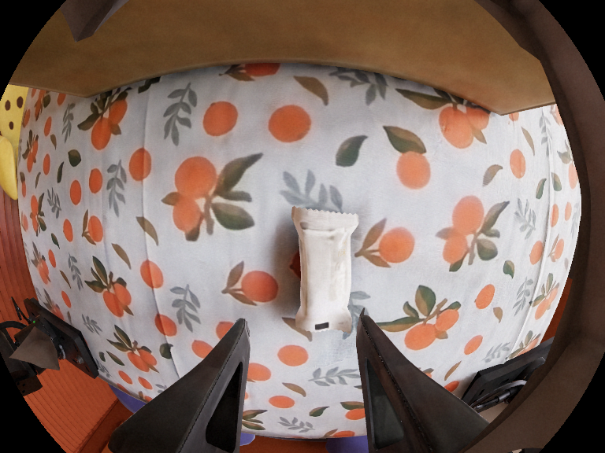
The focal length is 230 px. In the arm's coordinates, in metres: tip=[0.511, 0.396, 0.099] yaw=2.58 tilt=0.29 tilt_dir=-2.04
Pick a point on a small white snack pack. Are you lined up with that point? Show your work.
Small white snack pack: at (332, 251)
Where the gripper would land: (304, 305)
Gap right in the image ≈ 0.014 m
Gap up in the image ≈ 0.031 m
Image right, in the arm's axes = (cos(yaw), sin(yaw)) = (cos(2.58), sin(2.58)) = (-0.846, 0.533)
Image up, in the arm's axes = (-sin(yaw), cos(yaw)) = (-0.533, -0.846)
Move = gap right × image right + gap up × image up = 0.014 × (-0.846, 0.533) + 0.031 × (-0.533, -0.846) = (-0.028, -0.019) m
Goal = tip + move = (0.511, 0.396) + (-0.028, -0.019) = (0.483, 0.377) m
Length of the move = √((-0.028)² + (-0.019)²) = 0.034 m
Lined up (within 0.02 m)? 0.034 ≥ 0.02, so no
